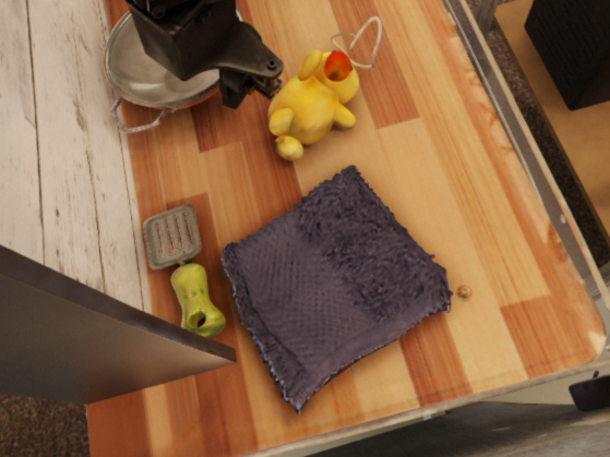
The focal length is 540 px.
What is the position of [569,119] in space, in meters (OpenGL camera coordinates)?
(0.359, 0.149, -0.738)

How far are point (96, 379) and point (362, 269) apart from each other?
153 mm

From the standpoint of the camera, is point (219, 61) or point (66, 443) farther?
point (66, 443)

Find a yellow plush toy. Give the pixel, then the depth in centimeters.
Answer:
(319, 83), 34.2 centimeters

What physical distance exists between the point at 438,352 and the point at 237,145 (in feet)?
0.60

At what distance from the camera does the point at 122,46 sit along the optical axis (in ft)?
1.24

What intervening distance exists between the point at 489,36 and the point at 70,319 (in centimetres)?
101.3

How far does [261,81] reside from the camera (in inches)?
11.71

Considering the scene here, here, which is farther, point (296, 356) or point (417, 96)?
point (417, 96)

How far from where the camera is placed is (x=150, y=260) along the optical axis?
321mm

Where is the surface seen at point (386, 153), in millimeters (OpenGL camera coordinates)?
(53, 49, -349)

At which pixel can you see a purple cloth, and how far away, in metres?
[320,277], 0.319 metres

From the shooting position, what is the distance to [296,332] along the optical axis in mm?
307

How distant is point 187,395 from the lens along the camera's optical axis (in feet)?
1.01

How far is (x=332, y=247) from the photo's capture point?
12.62 inches

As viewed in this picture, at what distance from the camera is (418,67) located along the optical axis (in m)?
0.37

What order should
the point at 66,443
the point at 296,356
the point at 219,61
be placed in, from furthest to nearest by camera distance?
the point at 66,443, the point at 296,356, the point at 219,61

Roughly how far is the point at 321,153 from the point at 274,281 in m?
0.09

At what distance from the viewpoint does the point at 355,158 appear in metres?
0.35
